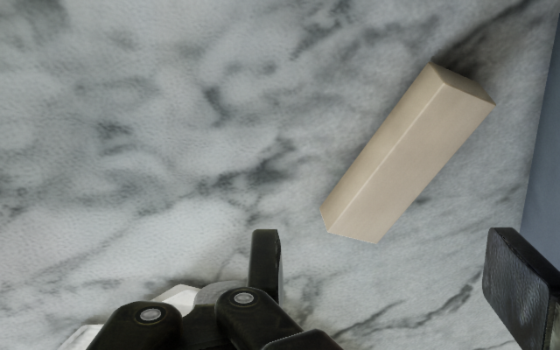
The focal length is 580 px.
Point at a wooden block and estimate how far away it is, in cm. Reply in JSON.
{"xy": [412, 153], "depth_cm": 20.8}
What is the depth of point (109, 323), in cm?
10.9
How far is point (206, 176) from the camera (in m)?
0.21
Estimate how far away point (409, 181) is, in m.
0.22
